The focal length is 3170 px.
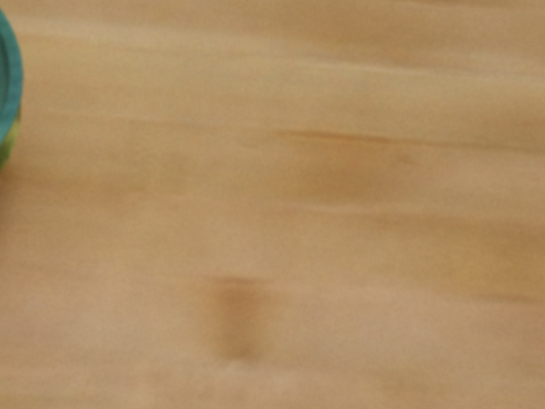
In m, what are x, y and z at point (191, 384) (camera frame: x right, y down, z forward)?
(-0.023, 0.052, 0.913)

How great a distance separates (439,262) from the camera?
95.8 centimetres

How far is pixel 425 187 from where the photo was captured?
3.215ft

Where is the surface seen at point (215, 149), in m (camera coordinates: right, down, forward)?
(-0.018, -0.017, 0.982)

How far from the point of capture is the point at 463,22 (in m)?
1.035

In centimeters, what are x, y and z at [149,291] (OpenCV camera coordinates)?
(-3.6, 2.6, 93.7)

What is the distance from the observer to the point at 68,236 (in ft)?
3.114

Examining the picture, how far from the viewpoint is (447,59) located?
102.2 centimetres

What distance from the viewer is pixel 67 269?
37.00 inches

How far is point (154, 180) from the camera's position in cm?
96.9

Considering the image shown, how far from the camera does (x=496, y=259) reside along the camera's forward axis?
3.154 feet

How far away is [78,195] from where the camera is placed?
3.155 feet
